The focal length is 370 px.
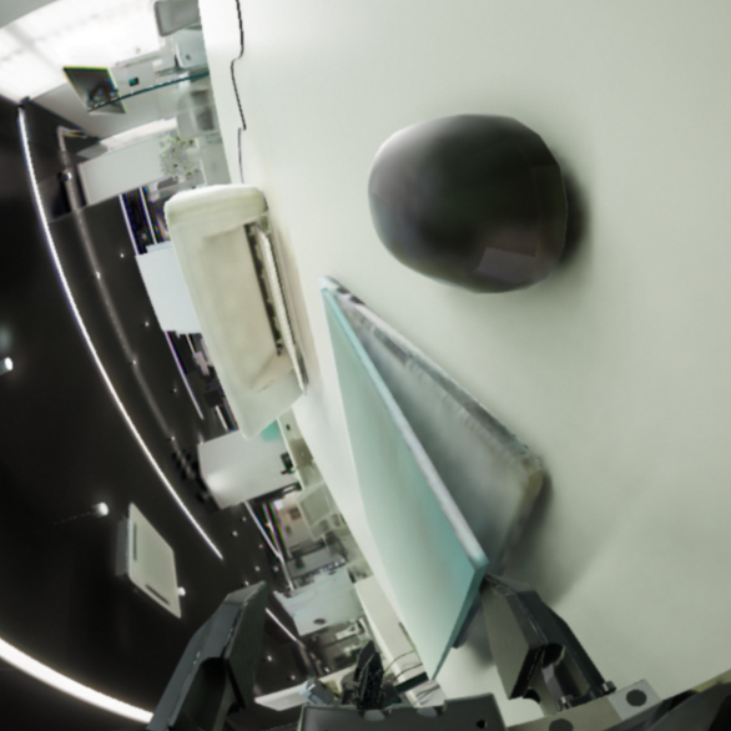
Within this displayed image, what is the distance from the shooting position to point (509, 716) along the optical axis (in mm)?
258

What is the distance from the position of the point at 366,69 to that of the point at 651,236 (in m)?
0.17

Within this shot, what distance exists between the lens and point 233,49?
0.41 m

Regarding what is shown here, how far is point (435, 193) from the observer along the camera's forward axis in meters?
0.10

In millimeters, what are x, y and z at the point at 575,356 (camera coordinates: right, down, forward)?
(70, -3, 111)

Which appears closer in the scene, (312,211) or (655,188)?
(655,188)

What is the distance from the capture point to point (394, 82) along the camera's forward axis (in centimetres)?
14.0

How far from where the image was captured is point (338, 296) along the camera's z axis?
0.966ft

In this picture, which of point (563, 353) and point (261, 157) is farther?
point (261, 157)

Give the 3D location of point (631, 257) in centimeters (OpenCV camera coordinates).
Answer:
(7.1, -2.9, 7.9)

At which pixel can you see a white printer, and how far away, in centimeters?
[232,231], 52.7 centimeters

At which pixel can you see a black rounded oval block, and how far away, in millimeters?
(492, 195), 87 millimeters

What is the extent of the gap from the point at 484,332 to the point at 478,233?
0.228ft

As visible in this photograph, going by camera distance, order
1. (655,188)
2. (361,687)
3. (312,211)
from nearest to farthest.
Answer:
1. (655,188)
2. (312,211)
3. (361,687)

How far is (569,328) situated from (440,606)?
153mm

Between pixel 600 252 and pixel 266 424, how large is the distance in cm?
62.7

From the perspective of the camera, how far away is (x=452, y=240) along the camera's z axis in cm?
10.0

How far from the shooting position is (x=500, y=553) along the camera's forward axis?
173mm

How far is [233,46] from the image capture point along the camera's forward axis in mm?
409
